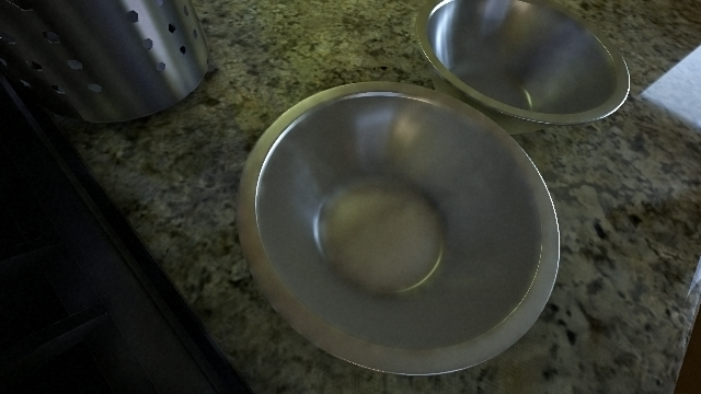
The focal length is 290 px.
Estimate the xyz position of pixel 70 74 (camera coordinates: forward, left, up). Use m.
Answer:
(0.155, 0.150, 0.066)

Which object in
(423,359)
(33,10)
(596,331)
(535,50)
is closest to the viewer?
(423,359)

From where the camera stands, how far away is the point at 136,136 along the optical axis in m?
0.188

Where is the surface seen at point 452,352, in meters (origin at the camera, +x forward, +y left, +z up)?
(0.099, -0.035, -0.053)

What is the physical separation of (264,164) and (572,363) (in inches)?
7.08

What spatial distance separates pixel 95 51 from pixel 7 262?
108 millimetres

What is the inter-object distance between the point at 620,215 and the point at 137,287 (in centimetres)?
28.0

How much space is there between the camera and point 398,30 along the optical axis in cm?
26.9

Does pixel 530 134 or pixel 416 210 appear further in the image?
pixel 530 134

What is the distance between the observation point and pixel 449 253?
0.163 metres

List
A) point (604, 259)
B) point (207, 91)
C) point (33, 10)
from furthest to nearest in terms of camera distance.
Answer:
1. point (207, 91)
2. point (604, 259)
3. point (33, 10)

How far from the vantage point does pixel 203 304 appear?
143 millimetres

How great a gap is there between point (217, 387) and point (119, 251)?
77 millimetres

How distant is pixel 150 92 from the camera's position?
18.2cm

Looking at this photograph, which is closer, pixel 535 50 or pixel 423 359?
pixel 423 359

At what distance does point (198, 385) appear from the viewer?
0.111 m

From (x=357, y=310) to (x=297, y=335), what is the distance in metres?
0.034

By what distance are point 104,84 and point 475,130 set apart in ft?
0.690

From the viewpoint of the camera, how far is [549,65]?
22.8 cm

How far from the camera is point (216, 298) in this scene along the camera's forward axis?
0.145 meters

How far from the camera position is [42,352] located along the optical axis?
0.350ft

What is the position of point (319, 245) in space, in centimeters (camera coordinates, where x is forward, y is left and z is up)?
(16.0, 1.7, -2.7)

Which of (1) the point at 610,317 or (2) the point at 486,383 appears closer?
(2) the point at 486,383
